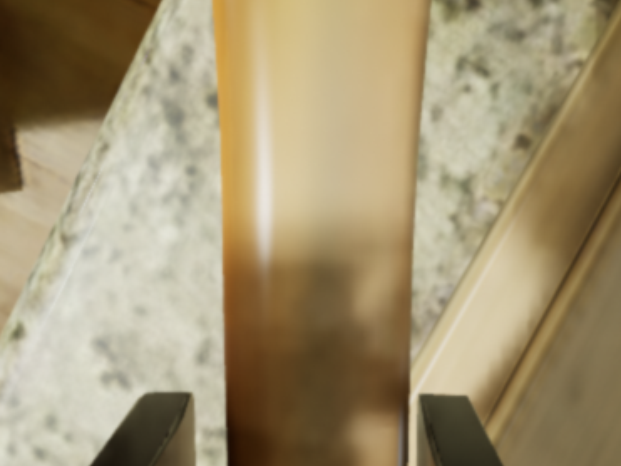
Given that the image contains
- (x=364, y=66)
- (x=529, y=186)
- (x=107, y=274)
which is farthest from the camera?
(x=107, y=274)

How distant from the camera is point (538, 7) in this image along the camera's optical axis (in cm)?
25.1

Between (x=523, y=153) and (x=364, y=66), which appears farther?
(x=523, y=153)

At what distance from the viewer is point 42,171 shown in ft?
3.679

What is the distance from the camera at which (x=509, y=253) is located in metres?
0.244

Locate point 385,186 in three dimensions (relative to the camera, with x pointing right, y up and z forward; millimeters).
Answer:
(8, 5, 90)

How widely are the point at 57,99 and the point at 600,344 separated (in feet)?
3.285

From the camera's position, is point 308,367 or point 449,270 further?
point 449,270

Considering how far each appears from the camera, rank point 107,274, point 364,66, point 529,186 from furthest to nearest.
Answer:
point 107,274, point 529,186, point 364,66

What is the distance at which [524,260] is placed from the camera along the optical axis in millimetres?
244

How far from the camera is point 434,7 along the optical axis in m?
0.252

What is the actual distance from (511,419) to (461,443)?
6.13 inches

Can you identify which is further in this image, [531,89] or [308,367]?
[531,89]

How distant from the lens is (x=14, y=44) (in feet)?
3.613

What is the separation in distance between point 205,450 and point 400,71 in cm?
20.9

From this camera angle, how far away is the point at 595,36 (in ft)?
0.824

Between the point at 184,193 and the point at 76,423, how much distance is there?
3.35 inches

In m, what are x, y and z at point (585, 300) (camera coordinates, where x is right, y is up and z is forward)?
(0.078, -0.019, 0.227)

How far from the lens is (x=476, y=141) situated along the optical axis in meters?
0.256

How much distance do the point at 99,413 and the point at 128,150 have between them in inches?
3.45

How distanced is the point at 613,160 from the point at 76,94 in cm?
97.4

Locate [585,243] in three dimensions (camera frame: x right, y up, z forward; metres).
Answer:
(0.082, -0.003, 0.238)

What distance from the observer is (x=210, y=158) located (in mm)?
260
